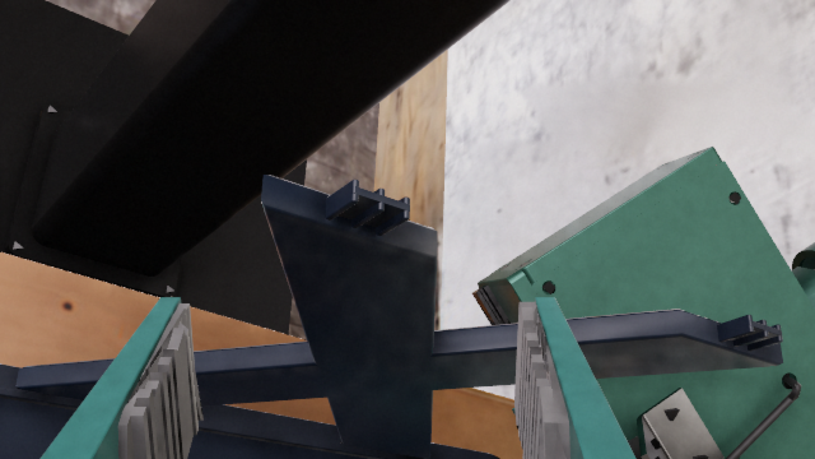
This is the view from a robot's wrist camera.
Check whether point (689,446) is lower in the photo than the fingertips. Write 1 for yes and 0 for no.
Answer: 1.
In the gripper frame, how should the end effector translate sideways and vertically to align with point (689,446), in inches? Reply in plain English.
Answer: The alignment correction needed for point (689,446) in the tool frame is 4.0 in to the right and 3.3 in down.
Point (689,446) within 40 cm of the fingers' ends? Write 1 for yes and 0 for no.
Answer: 1
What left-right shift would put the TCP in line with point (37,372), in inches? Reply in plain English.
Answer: To be in line with point (37,372), the fingertips should slide 3.9 in to the left.
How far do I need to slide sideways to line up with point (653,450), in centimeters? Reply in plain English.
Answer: Seen from the wrist camera, point (653,450) is offset from the fingertips by 8.6 cm to the right.
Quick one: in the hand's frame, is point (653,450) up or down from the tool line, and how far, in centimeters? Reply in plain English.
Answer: The up/down offset of point (653,450) from the tool axis, in the gripper's frame, is 7.5 cm down.
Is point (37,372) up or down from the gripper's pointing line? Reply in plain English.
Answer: For pointing at point (37,372), the required vertical shift in the tool frame is down.
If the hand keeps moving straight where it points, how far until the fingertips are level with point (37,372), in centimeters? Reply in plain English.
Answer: In the gripper's forward direction, the gap from the tips to point (37,372) measures 8.1 cm.
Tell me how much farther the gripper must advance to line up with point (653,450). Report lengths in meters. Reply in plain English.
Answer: Moving straight along its axis, the tool tip reaches the level of point (653,450) after 0.083 m.
